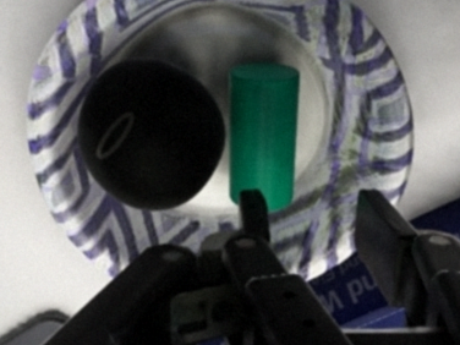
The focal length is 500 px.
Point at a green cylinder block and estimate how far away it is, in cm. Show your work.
Location: (256, 93)
Edge pixels: (228, 137), (296, 137)
Apparent span = 296 − 228 = 68 px
Real span ≈ 2.8 cm
Depth = focal length × real span / apparent span = 500 × 2.8 / 68 = 20.6 cm
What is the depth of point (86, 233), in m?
0.209
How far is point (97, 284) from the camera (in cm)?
26.6
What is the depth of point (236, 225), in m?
0.246
